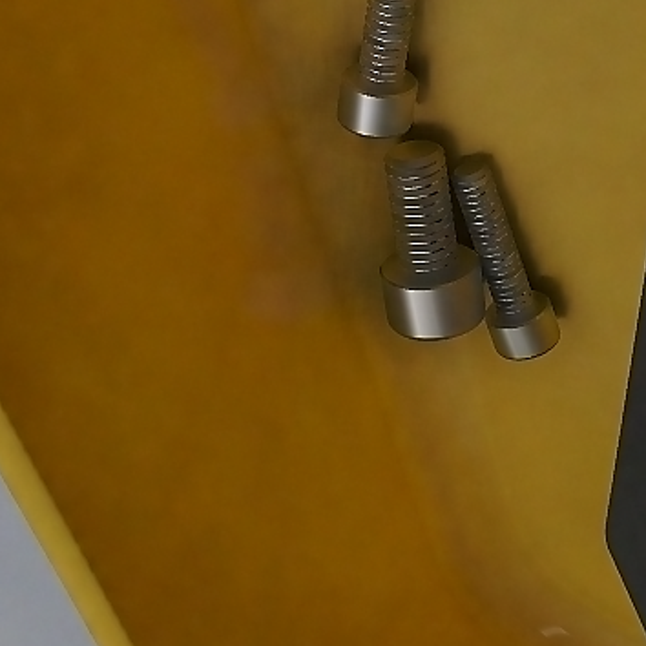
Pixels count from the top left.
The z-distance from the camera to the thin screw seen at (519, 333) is 158 millimetres.
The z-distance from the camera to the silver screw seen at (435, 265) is 155 millimetres.
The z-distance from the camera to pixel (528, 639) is 204 millimetres.
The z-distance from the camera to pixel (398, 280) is 156 millimetres.
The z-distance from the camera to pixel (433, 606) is 193 millimetres.
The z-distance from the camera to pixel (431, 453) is 185 millimetres.
